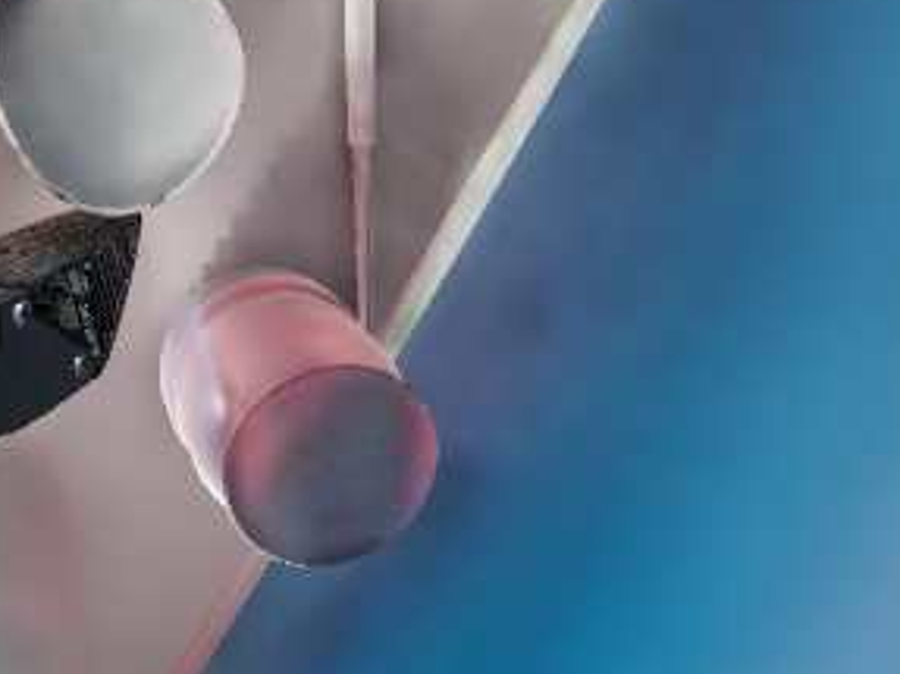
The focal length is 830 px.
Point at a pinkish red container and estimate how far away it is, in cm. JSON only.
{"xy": [324, 440], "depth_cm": 21.0}
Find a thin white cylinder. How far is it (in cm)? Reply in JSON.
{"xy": [355, 23], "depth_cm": 27.4}
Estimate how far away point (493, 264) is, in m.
0.285
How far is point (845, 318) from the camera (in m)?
0.160
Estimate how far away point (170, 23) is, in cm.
15.8
